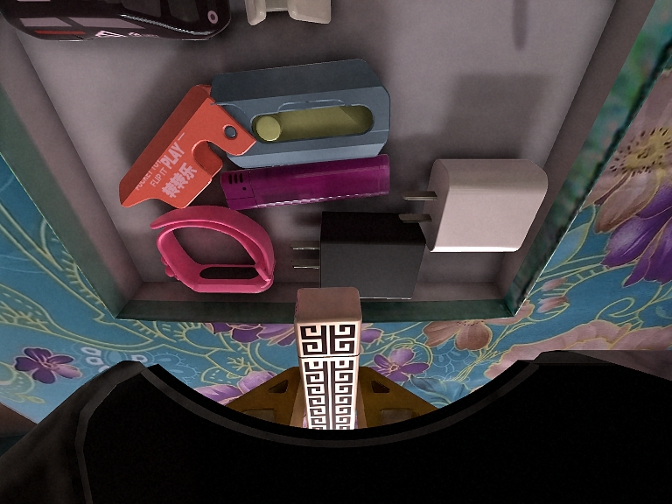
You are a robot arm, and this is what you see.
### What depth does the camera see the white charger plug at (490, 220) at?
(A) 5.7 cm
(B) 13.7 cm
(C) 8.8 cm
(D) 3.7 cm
(B)

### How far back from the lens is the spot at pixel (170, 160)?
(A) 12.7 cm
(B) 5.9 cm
(A)

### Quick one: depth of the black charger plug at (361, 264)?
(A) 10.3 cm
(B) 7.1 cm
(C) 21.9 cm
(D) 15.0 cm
(D)

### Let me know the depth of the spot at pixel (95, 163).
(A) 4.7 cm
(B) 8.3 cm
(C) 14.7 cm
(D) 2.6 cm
(C)

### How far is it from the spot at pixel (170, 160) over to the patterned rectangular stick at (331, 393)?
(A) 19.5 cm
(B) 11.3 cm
(B)

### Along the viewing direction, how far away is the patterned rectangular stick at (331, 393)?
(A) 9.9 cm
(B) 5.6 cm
(A)

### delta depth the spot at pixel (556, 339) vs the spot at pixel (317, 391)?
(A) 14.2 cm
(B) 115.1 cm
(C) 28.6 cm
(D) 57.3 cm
(A)

